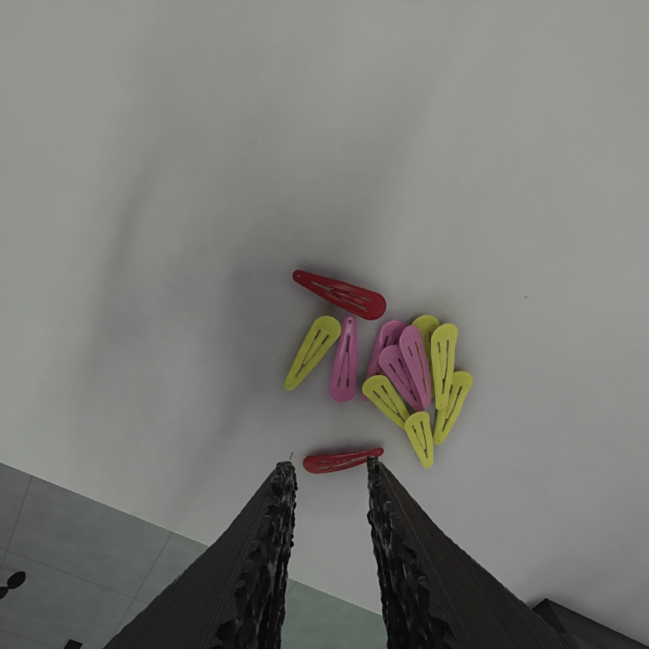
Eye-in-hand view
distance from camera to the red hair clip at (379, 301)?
12.4 cm.
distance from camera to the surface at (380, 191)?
11.4 cm.
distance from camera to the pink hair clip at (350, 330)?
12.7 cm.
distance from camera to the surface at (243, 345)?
13.4 cm.
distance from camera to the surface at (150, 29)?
10.0 cm.
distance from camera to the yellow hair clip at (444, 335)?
12.2 cm.
